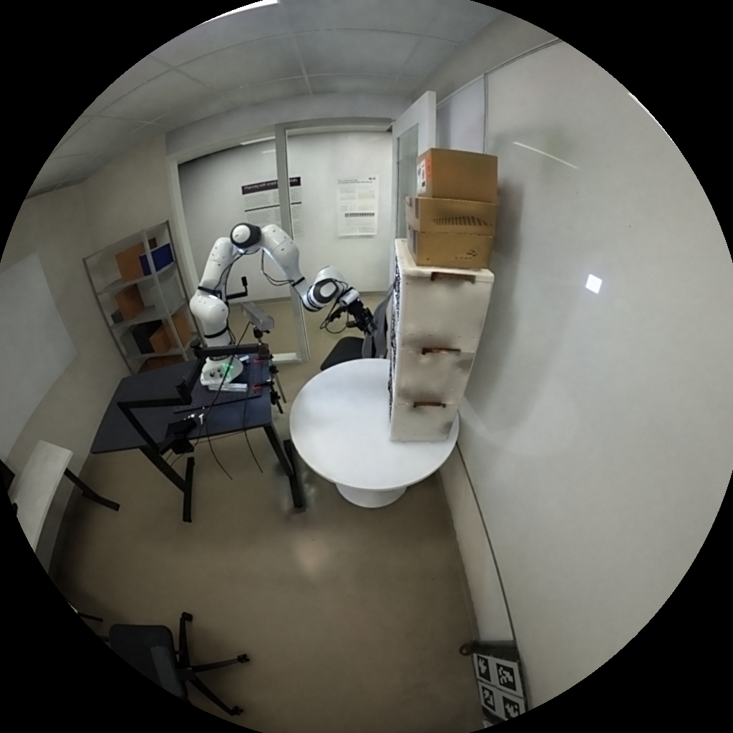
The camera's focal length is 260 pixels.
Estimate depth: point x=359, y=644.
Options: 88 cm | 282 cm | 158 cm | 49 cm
88 cm
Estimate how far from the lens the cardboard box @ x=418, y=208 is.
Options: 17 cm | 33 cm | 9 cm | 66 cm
66 cm
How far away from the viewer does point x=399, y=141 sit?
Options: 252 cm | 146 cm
146 cm
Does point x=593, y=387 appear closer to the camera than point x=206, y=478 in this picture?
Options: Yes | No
Yes
